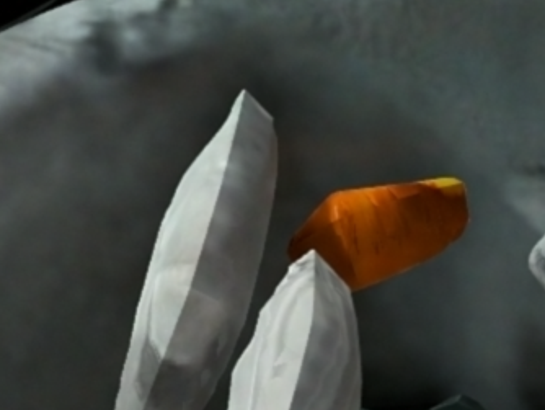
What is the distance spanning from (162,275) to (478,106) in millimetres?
117

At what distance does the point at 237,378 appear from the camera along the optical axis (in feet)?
0.678

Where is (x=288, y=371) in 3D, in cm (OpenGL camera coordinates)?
(0.3, -2.8, -17.7)

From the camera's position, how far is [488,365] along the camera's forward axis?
339mm

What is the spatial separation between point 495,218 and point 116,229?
0.110 metres

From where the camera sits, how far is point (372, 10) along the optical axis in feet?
0.953

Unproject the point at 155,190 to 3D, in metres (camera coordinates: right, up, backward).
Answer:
(-0.033, 0.004, -0.293)

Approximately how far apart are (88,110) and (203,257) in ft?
0.258

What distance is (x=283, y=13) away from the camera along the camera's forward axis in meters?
0.290

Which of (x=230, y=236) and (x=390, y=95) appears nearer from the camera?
(x=230, y=236)

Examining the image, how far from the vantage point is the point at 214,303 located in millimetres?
214

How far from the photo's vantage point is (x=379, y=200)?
26.0cm

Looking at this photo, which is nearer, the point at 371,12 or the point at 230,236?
the point at 230,236

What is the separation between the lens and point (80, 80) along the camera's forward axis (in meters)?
0.275

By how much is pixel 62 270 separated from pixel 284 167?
71 mm

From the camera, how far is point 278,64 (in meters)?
0.294
